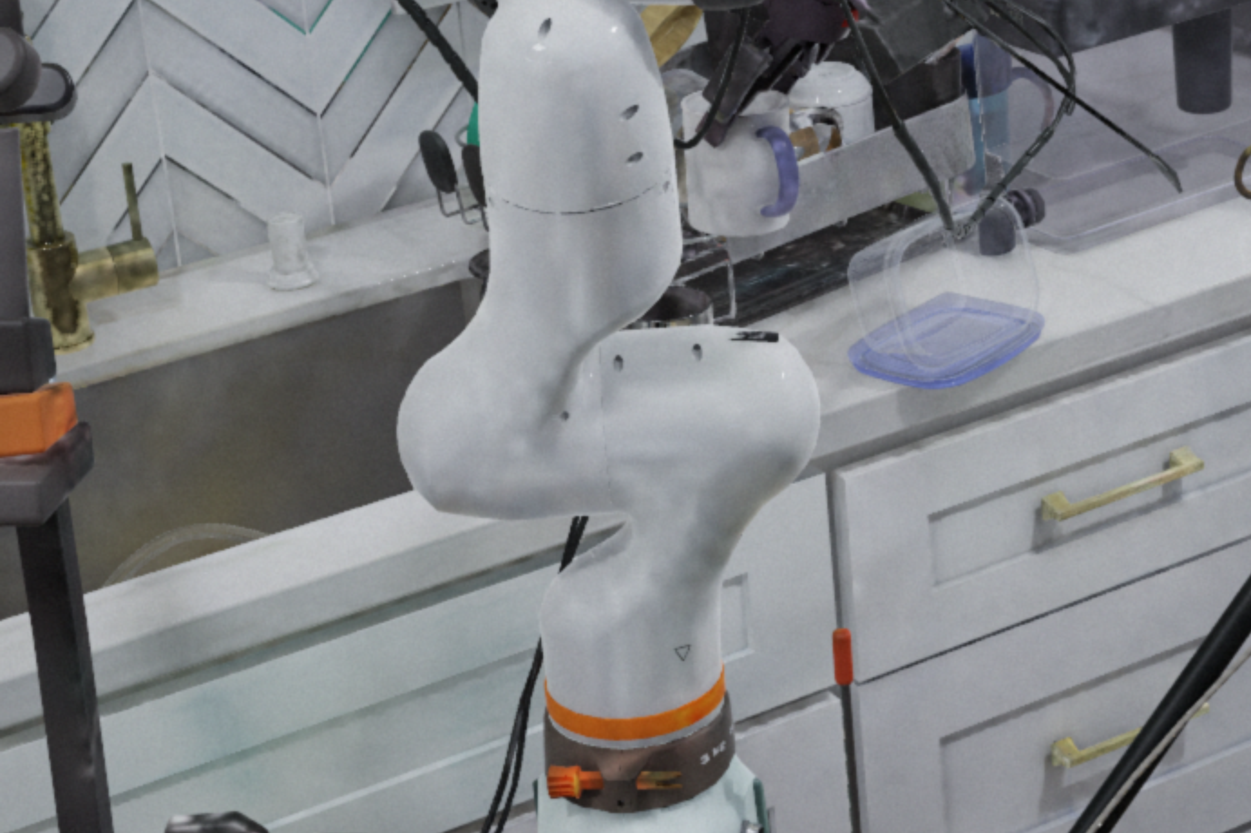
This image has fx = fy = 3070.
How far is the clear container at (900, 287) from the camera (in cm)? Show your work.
Actual span ≈ 15.2 cm
Edges: (860, 327), (1029, 247)
Apparent span = √((1029 − 860)² + (327 − 247)²) = 187 px
Depth = focal length × actual span / apparent span = 3070 × 15.2 / 187 = 249.5 cm
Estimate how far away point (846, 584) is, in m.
2.40
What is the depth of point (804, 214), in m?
2.49
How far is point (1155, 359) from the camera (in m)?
2.53
